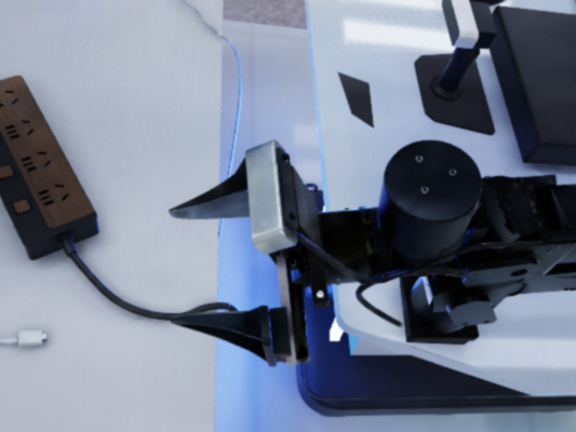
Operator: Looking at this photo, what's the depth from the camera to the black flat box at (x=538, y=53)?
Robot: Approx. 78.5 cm.
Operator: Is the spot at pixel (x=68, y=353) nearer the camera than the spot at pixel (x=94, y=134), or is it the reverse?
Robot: The spot at pixel (x=68, y=353).
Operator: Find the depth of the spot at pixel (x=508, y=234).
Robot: Approx. 44.0 cm.
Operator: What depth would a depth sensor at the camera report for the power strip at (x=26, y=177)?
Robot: Approx. 58.0 cm.
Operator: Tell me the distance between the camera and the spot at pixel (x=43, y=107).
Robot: Approx. 65.9 cm.
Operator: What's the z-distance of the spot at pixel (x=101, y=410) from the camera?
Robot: Approx. 51.5 cm.
